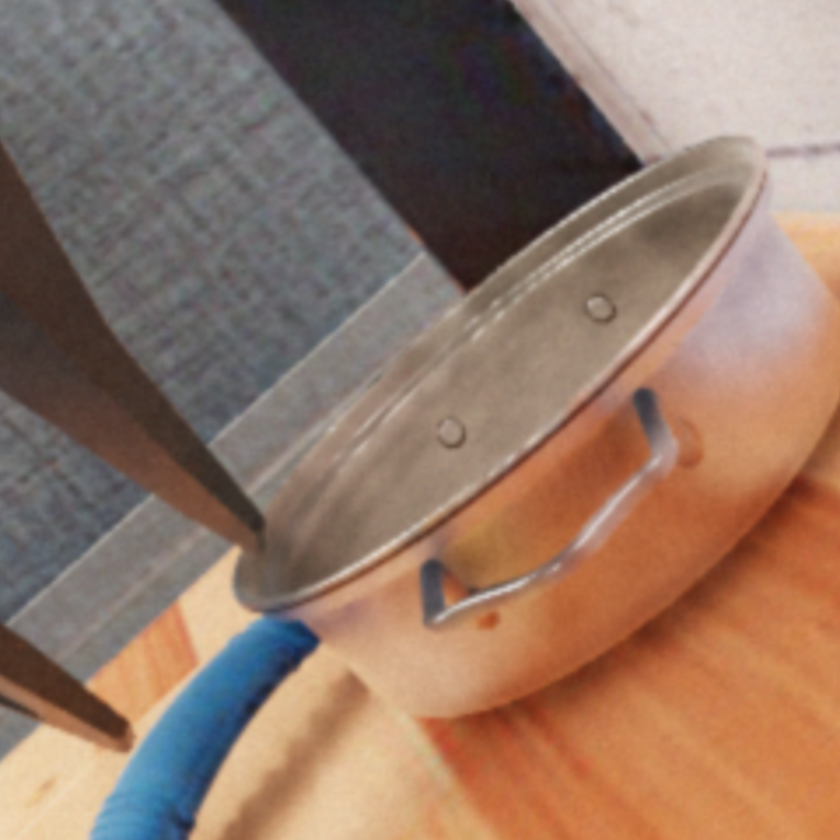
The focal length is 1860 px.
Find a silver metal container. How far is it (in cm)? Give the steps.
Location: (659, 393)
Edge pixels: (336, 652), (797, 249)
Size in pixels = sqrt((797 - 336)^2 + (652 - 249)^2) = 612 px
Actual size: about 8.3 cm
Depth = focal length * actual size / size in pixels = 1860 * 8.3 / 612 = 25.2 cm
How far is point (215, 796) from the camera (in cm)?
31.7
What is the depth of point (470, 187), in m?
0.394
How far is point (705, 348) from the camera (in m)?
0.235
